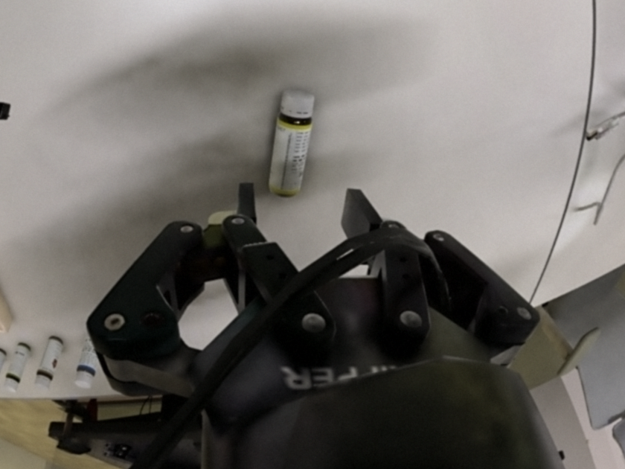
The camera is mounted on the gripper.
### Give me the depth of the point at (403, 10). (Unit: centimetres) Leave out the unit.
20.0

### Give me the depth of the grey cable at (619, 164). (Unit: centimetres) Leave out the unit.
26.6

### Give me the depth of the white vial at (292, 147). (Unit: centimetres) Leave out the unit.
23.0

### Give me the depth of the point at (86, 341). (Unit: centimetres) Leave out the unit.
33.8

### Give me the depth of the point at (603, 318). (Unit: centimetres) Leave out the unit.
117.0

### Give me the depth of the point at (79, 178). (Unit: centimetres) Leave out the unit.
23.2

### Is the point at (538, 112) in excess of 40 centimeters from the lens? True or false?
False.

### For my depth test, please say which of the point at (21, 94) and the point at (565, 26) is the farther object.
point at (565, 26)

